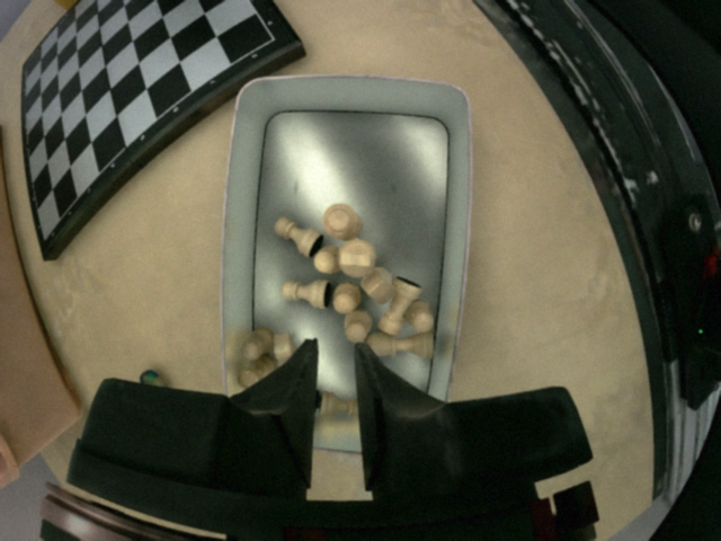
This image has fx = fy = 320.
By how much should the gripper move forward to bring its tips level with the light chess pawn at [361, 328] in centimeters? 1.4
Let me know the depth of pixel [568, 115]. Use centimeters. 18.5
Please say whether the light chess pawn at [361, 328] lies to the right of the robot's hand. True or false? true
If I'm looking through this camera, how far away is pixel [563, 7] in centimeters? 16.0
